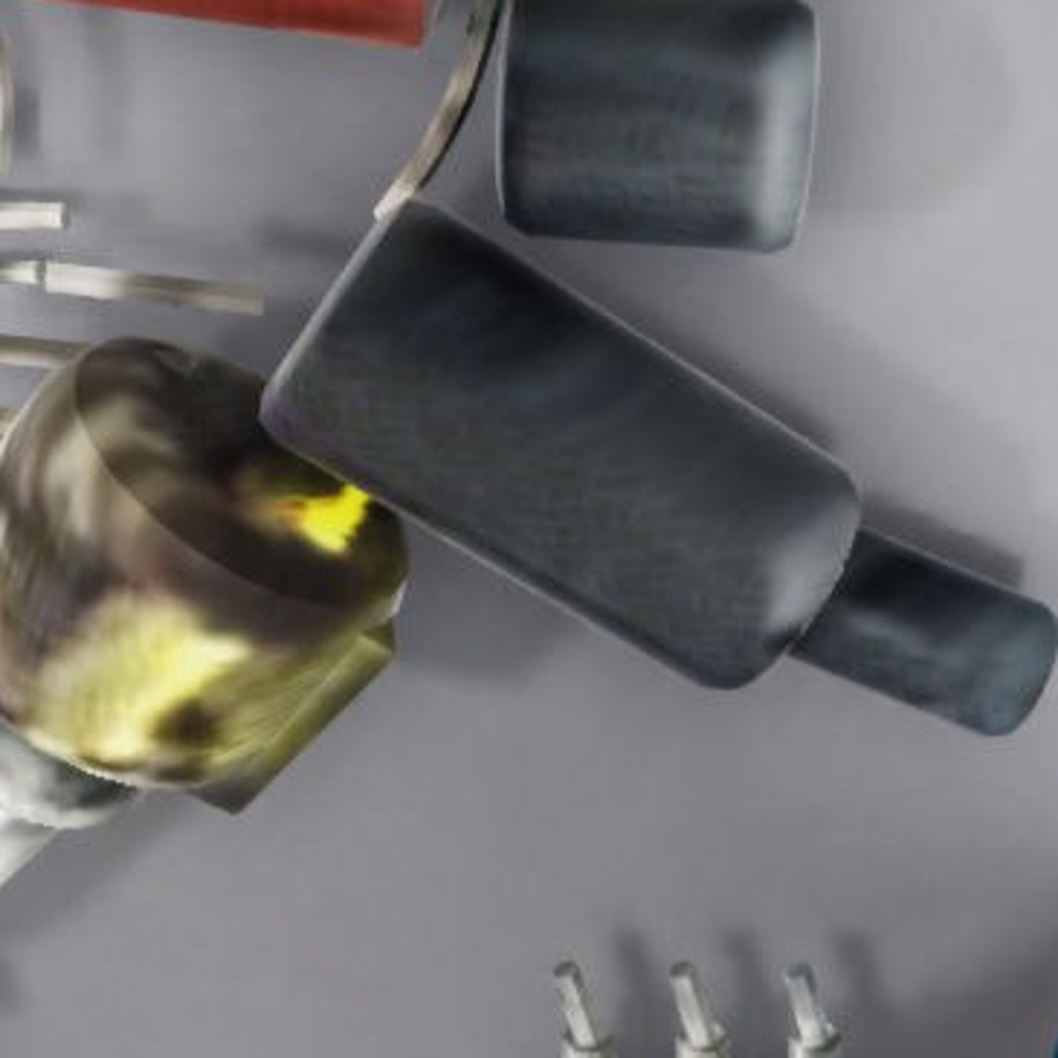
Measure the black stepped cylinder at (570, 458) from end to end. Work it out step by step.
Actual size ≈ 3.6 cm
Endpoints: (324, 301), (1001, 735)
Size in pixels = √((1001 − 324)² + (735 − 301)²) = 804 px
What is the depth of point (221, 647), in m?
0.072
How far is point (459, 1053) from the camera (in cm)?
10.4
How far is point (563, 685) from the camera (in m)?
0.093
